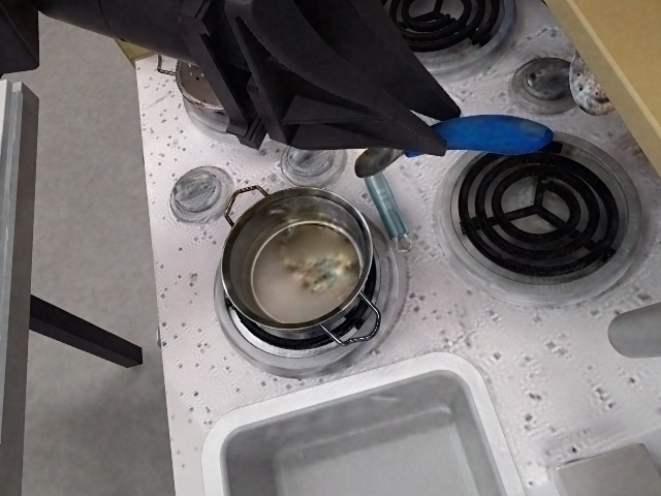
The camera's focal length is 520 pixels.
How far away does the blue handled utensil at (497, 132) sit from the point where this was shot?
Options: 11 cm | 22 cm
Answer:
22 cm
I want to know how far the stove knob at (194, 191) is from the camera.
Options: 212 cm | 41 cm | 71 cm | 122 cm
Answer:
41 cm
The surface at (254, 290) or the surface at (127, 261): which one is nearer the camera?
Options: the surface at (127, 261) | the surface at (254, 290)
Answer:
the surface at (254, 290)
